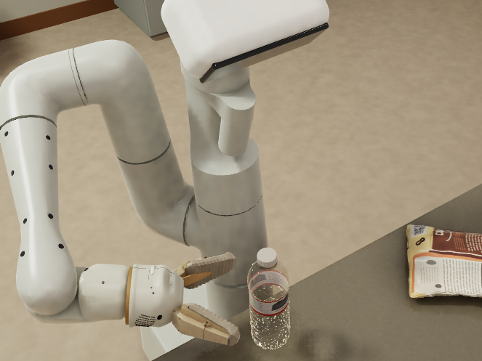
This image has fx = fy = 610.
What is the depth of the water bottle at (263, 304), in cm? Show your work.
Actual size ≈ 6.1 cm
Edge pixels: (249, 305), (289, 304)
Apparent size = √((289 − 249)² + (305 − 304)²) = 40 px
Depth = focal length × actual size / apparent size = 610 × 6.1 / 40 = 93.0 cm
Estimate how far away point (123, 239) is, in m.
2.334
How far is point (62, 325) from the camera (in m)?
2.032
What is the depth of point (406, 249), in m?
1.152
